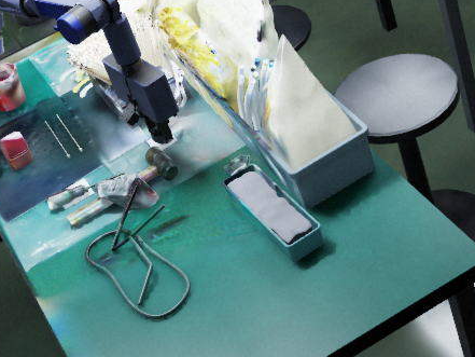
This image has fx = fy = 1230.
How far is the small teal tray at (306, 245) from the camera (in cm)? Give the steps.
True span ~ 7.5 cm
Edges: (258, 227), (289, 195)
Apparent span = sqrt((289 - 258)**2 + (227 - 195)**2) = 45 px
Distance from the camera = focal length * true span / apparent span = 1230 * 7.5 / 45 = 205.0 cm
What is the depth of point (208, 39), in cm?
224.0
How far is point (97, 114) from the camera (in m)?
2.441
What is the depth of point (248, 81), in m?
2.255
